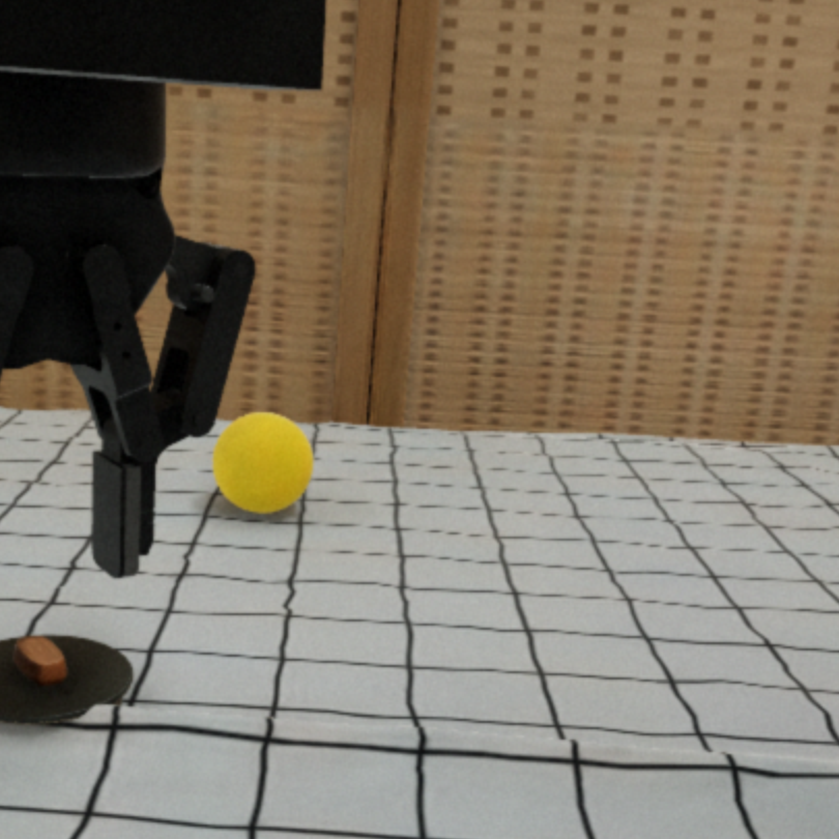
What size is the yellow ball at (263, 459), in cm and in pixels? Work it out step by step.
True size ≈ 4.9 cm
Edge pixels: (263, 412), (263, 513)
Size in the image = 513 − 412 = 101 px
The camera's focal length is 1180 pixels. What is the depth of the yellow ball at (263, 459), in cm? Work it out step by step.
Depth = focal length × true size / size in the image = 1180 × 4.9 / 101 = 57.2 cm
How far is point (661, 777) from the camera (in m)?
0.36
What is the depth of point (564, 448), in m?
0.74
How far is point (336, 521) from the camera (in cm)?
58.2
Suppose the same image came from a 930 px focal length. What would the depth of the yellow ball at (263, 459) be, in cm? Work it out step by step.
Depth = focal length × true size / size in the image = 930 × 4.9 / 101 = 45.1 cm
